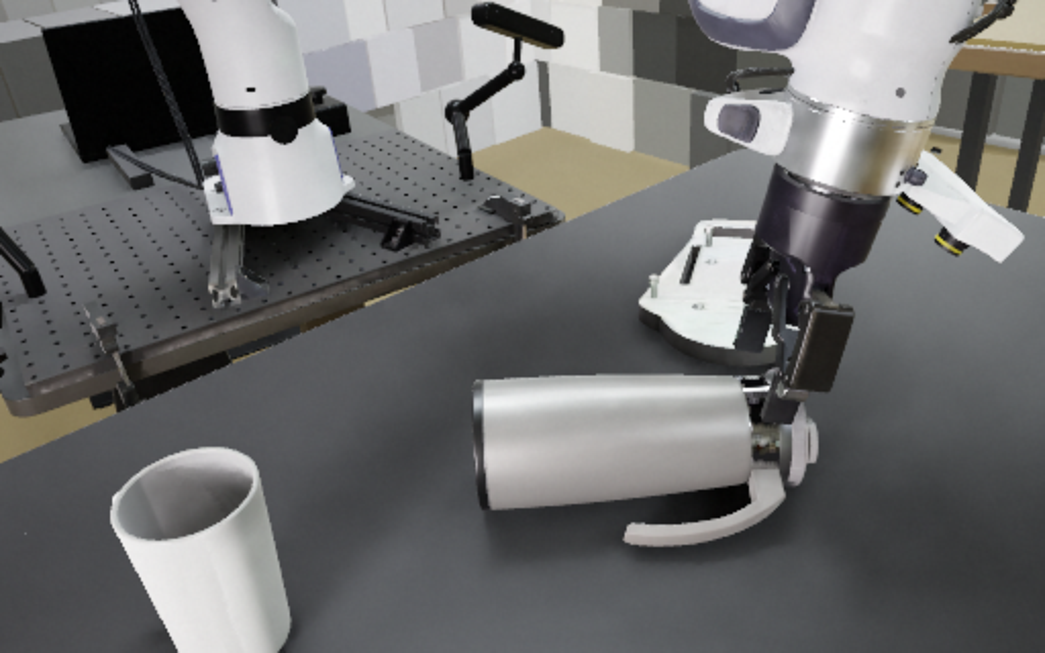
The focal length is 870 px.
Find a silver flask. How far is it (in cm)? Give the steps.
Position in the image: (568, 458)
Opposite edges: (473, 462), (791, 459)
Size in the image = √((791 - 473)² + (462 - 459)²) = 318 px
Actual size ≈ 22.4 cm
Depth = focal length · actual size / size in the image = 870 · 22.4 / 318 = 61.3 cm
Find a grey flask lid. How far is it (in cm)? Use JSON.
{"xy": [803, 435], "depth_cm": 60.5}
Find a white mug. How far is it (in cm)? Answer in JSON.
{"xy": [211, 554], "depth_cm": 48.7}
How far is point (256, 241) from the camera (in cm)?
113.0
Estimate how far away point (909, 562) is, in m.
0.58
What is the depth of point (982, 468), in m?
0.66
